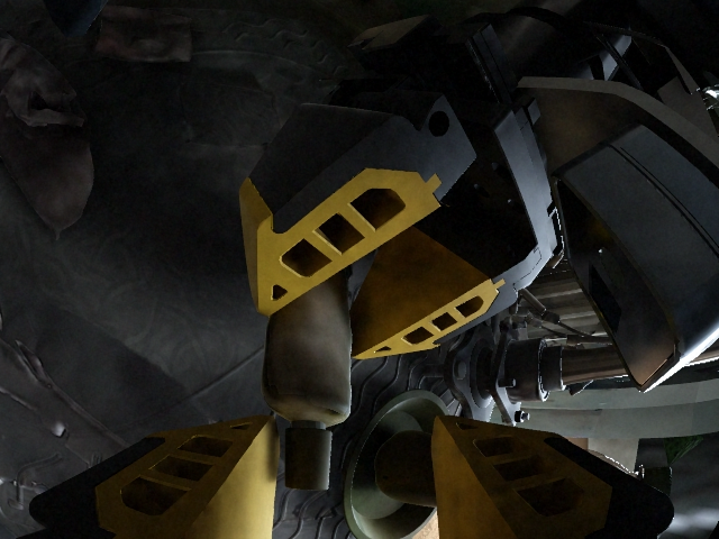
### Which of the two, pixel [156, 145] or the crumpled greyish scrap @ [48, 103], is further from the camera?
Pixel [156, 145]

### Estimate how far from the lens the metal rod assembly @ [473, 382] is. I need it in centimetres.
About 26.9 cm

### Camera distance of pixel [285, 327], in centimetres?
About 9.2 cm

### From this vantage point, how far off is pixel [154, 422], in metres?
About 0.126 m

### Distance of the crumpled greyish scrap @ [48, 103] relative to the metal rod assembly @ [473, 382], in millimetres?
About 367 mm

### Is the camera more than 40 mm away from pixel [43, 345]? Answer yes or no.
Yes

